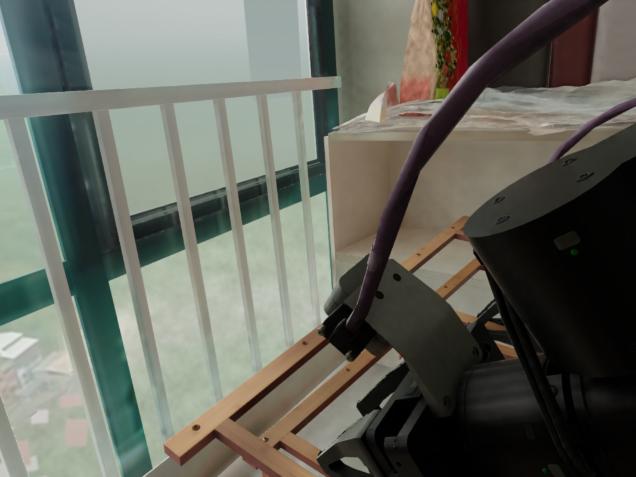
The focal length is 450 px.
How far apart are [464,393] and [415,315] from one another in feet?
0.136

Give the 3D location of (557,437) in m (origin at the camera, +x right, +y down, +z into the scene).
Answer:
(0.086, 0.072, 0.165)

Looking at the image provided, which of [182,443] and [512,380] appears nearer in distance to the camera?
[512,380]

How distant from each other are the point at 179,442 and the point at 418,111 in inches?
29.70

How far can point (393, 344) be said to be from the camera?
20.7cm

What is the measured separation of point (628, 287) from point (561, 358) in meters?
0.036

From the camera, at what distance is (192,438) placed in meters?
0.345

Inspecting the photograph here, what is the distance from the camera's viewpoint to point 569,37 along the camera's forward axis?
929 mm

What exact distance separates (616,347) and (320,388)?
0.419 meters

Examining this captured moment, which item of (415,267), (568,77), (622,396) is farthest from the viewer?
(568,77)

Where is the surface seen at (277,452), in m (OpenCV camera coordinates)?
(-0.031, 0.161, 0.335)

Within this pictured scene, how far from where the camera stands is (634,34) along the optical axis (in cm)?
85.8

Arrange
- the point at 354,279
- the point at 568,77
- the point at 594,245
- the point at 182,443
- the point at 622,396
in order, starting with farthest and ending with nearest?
the point at 568,77 > the point at 182,443 > the point at 354,279 > the point at 622,396 > the point at 594,245

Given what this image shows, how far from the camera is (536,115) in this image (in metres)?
0.771

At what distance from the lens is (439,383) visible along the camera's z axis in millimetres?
207

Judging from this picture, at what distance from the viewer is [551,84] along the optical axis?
972 millimetres

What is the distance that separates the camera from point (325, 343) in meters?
0.474

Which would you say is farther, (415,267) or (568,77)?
(568,77)

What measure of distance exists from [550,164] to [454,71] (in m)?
0.871

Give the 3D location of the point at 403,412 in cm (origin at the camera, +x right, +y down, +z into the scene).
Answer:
(4.2, 8.5, 22.1)

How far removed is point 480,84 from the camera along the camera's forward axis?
110mm

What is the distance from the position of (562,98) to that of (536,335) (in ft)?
2.654

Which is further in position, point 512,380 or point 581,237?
point 512,380
